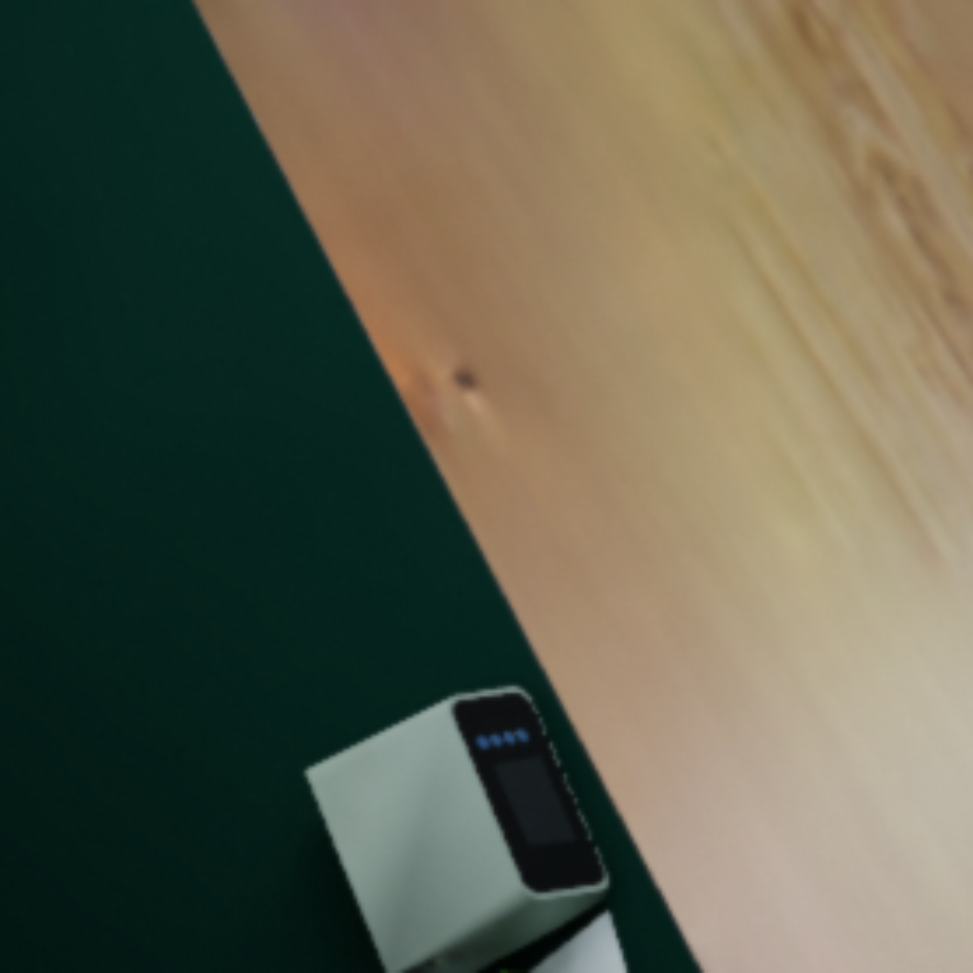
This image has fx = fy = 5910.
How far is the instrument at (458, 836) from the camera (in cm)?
439.8
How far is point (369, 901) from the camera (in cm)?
434.2
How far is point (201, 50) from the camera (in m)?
4.709
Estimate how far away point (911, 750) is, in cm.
520.7
